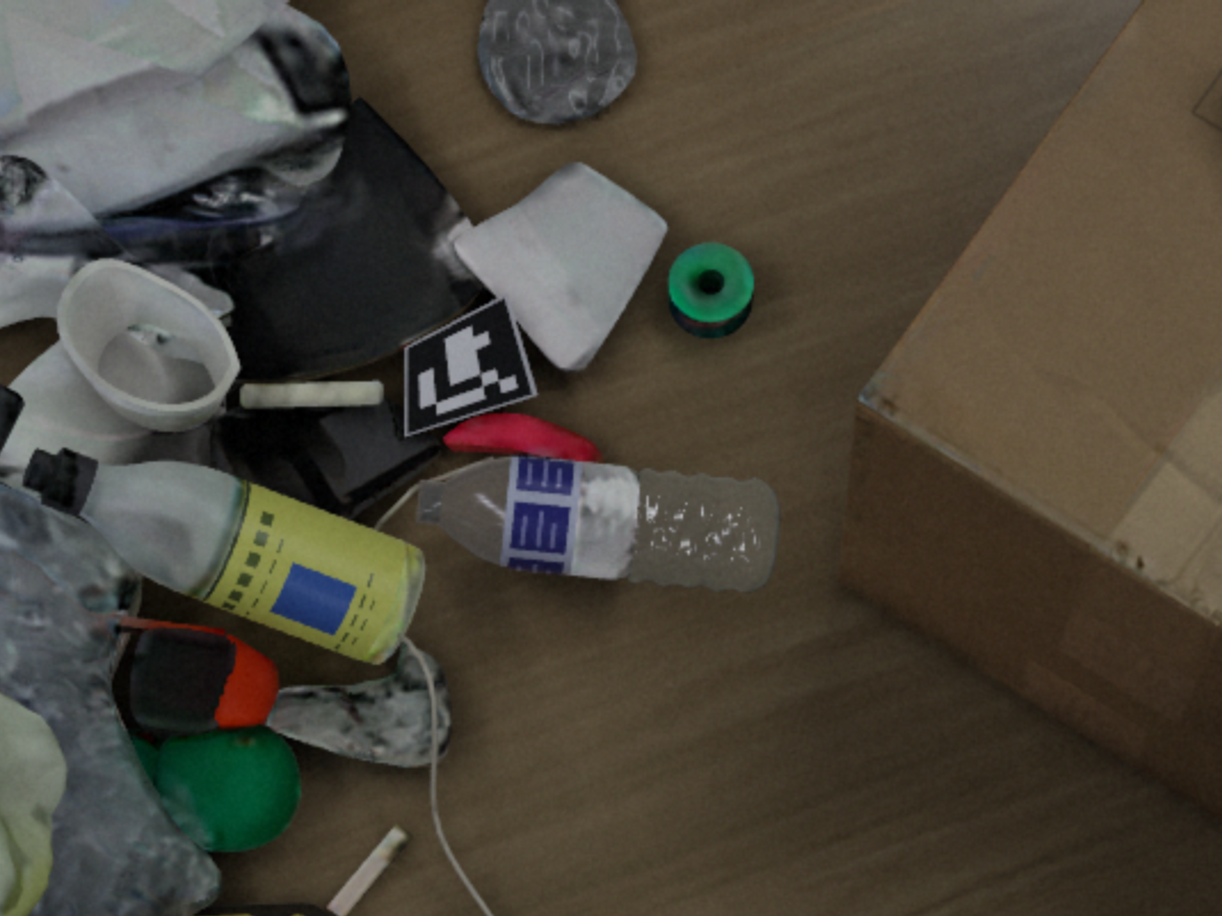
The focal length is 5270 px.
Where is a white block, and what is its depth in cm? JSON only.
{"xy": [597, 252], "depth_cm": 274.6}
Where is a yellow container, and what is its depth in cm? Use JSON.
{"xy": [359, 599], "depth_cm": 262.9}
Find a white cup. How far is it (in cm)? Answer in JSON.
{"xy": [122, 291], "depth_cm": 269.1}
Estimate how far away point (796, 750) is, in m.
2.67
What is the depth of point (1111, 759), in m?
2.67
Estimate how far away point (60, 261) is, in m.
2.71
